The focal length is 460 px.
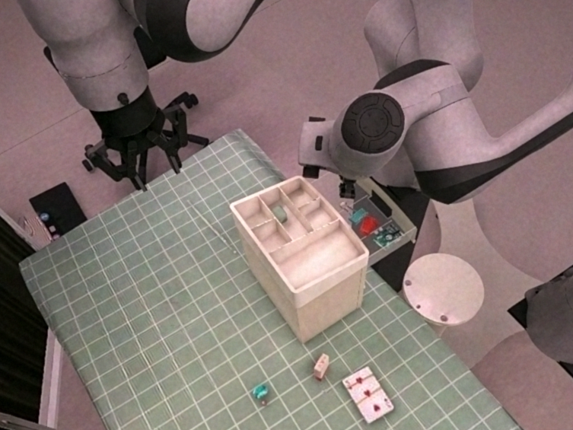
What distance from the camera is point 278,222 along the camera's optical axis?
80.4 cm

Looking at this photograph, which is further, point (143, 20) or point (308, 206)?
point (308, 206)

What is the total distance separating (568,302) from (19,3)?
866 millimetres

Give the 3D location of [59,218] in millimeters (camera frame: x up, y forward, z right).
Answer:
(-18, 2009, -1008)

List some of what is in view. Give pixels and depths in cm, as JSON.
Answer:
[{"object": "white organizer", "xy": [318, 265], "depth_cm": 79.8}]

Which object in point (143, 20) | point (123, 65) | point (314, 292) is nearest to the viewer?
point (143, 20)

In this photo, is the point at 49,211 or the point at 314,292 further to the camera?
the point at 49,211

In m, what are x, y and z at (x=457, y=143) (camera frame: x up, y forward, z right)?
(0.084, 0.555, 0.202)

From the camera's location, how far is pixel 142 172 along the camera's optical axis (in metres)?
2.046

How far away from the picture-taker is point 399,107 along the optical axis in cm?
52.7

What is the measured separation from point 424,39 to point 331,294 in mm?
454

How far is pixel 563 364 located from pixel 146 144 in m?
0.824

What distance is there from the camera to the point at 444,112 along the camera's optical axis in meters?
0.557

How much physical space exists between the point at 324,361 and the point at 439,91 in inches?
19.78

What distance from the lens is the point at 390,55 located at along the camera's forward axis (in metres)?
0.868

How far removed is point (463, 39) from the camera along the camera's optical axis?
77.6cm

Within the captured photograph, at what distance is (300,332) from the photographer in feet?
2.820

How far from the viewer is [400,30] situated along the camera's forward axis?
0.839 meters
